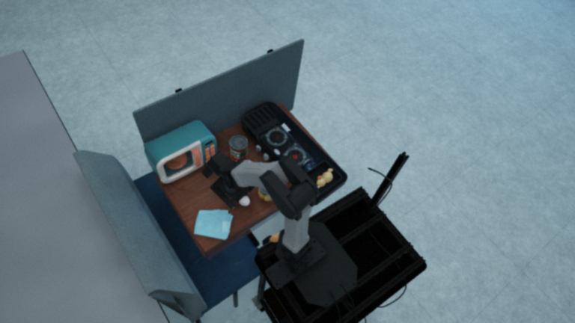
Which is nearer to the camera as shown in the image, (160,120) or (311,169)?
(160,120)

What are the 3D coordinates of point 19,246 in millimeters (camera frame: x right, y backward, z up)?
(-814, -1135, -258)

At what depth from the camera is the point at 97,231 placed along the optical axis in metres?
1.184

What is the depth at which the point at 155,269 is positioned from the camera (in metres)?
1.070

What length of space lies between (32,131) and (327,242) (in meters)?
1.129

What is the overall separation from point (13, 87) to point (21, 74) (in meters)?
0.074

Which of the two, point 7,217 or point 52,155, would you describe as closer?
point 7,217

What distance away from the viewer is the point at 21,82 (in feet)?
4.843

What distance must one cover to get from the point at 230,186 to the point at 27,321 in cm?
66.4

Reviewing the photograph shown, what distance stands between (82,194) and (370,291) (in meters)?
1.009

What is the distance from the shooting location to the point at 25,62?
1.535 meters

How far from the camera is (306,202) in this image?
872 mm

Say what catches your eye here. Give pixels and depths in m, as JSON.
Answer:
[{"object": "teal toy microwave", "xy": [182, 147], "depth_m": 1.242}, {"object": "light blue cloth", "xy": [206, 218], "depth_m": 1.268}, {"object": "tomato sauce can", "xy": [236, 142], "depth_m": 1.369}]

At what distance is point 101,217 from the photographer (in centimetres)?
121.0

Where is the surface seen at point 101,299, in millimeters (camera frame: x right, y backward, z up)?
(-535, -1077, -398)

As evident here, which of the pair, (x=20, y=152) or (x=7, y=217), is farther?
(x=20, y=152)

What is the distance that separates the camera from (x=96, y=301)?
107.3 centimetres

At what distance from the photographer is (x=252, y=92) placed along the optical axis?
1440 millimetres
